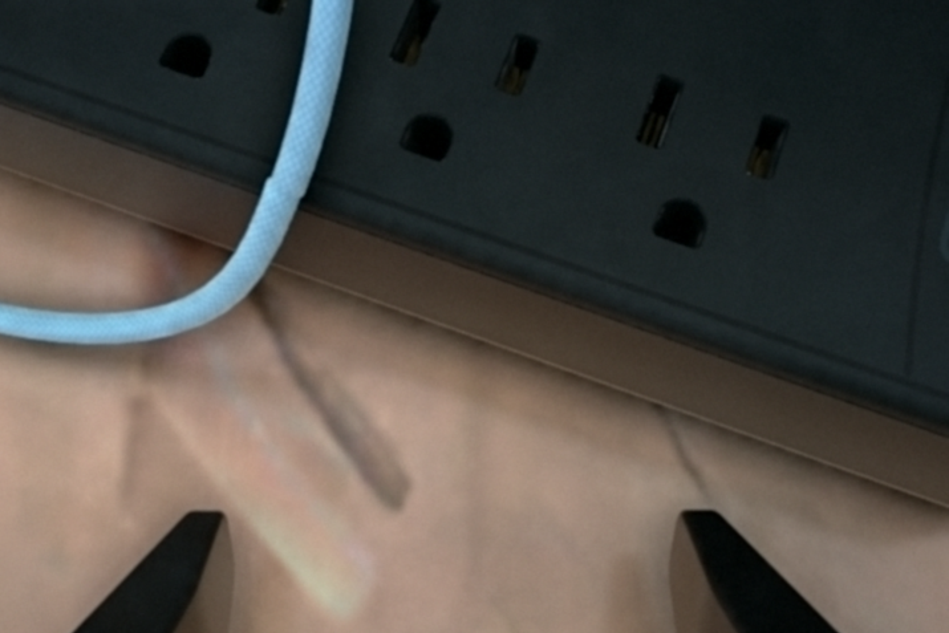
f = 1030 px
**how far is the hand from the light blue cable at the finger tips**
Around 0.041 metres.

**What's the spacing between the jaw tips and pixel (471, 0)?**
Around 0.064 metres.

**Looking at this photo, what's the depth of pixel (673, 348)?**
Around 0.115 metres.

